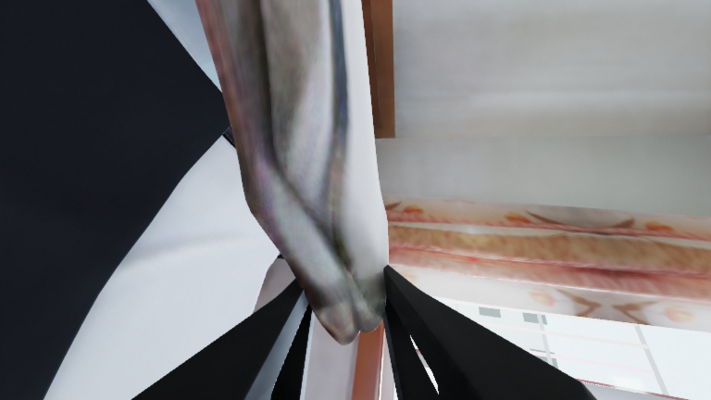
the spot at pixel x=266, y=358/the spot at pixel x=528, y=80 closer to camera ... The spot at pixel x=266, y=358
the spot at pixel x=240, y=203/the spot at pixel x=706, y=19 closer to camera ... The spot at pixel x=240, y=203
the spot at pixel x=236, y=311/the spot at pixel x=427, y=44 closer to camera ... The spot at pixel x=236, y=311
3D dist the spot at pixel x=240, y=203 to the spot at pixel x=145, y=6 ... 6.0 inches
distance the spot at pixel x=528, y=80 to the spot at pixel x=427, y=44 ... 21.4 inches
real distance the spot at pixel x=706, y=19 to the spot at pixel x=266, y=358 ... 67.6 inches
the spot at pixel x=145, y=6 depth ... 4.8 inches
